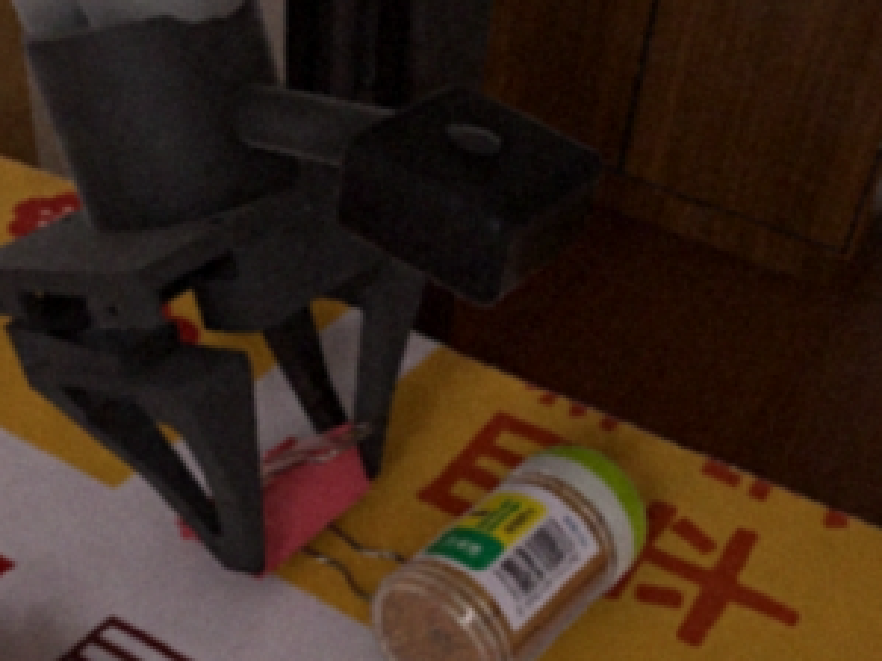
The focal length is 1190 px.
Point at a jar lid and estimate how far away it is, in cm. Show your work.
Pixel: (615, 511)
Edges: (543, 449), (637, 554)
Apparent span = sqrt((637 - 543)**2 + (554 - 449)**2) = 141 px
True span ~ 4.0 cm
Depth = focal length * true span / apparent span = 1190 * 4.0 / 141 = 33.8 cm
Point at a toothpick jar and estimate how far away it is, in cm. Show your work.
Pixel: (520, 532)
Edges: (439, 535), (548, 644)
Apparent span = sqrt((548 - 439)**2 + (644 - 535)**2) = 154 px
True span ~ 4.0 cm
Depth = focal length * true span / apparent span = 1190 * 4.0 / 154 = 30.9 cm
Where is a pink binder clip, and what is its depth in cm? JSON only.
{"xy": [328, 479], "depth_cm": 35.3}
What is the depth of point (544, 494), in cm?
31.8
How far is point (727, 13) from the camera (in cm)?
173.6
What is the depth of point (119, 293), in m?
0.257
